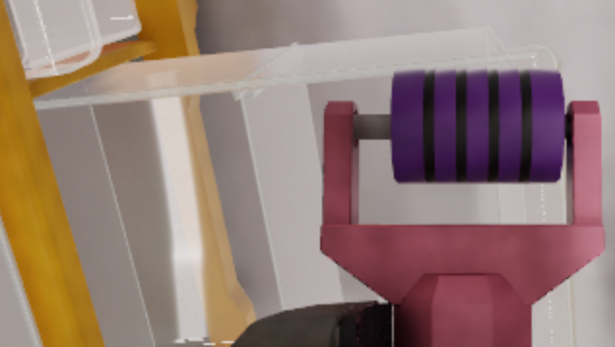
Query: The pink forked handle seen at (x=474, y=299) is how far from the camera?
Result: 12.5 centimetres
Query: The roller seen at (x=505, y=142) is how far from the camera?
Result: 12.9 centimetres
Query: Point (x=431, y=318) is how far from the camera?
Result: 12.7 centimetres
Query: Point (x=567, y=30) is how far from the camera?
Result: 25.8 centimetres
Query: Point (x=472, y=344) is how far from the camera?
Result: 12.5 centimetres
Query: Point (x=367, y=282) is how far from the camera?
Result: 13.5 centimetres
